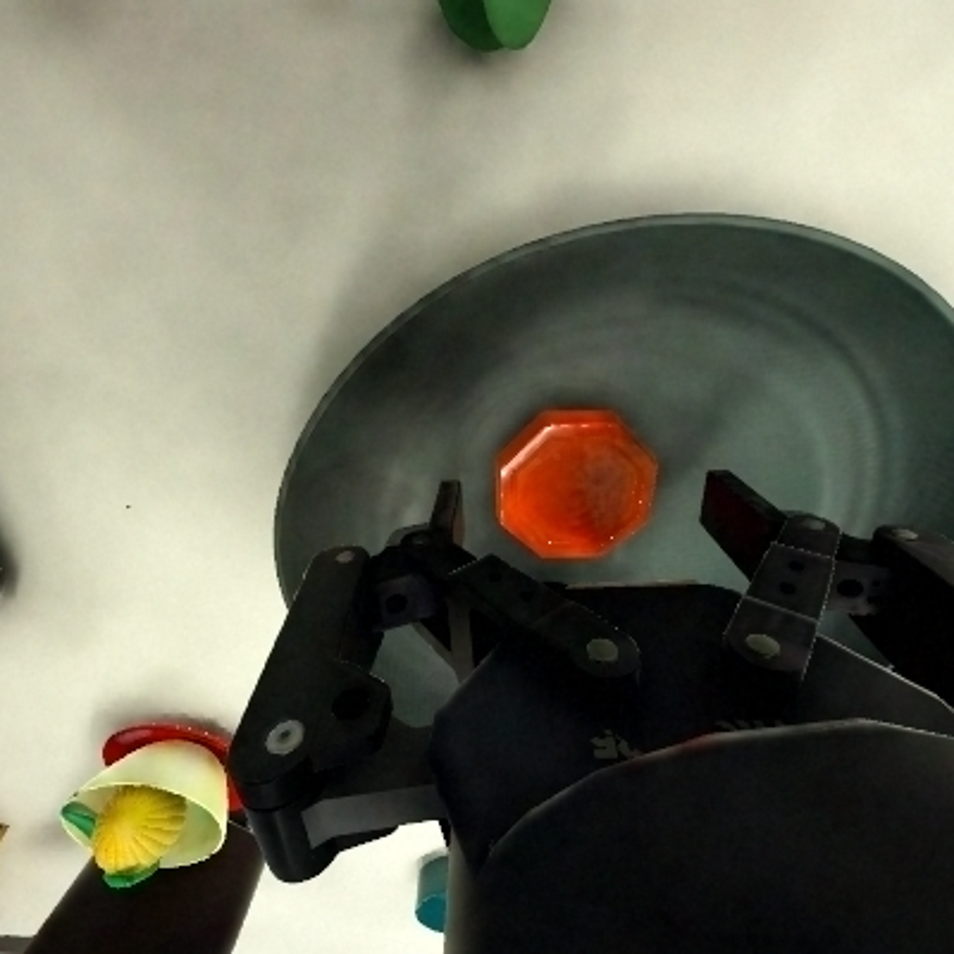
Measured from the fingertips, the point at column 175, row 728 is 273 mm away.
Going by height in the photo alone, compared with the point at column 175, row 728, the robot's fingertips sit higher.
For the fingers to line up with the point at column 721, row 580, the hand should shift 74 mm to the right.
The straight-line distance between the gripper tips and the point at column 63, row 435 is 197 mm.
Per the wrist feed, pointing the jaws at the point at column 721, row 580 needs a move down.
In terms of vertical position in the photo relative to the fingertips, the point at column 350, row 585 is further down.
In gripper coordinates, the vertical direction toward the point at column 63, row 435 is up.
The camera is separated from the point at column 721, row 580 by 205 mm.
